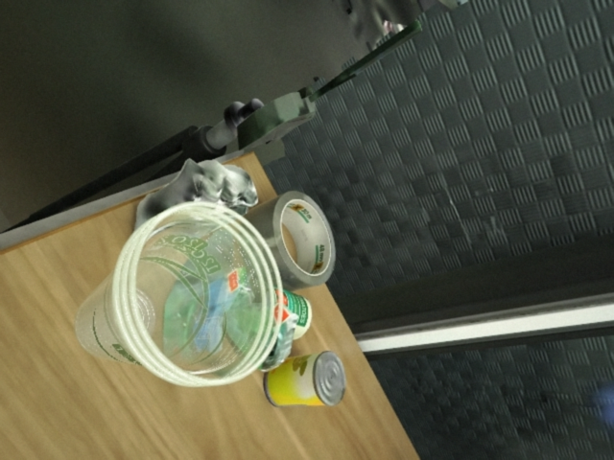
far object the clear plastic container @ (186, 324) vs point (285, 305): Point (285, 305)
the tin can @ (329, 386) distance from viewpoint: 32.3 centimetres
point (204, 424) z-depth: 29.3 centimetres
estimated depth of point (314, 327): 43.4 centimetres
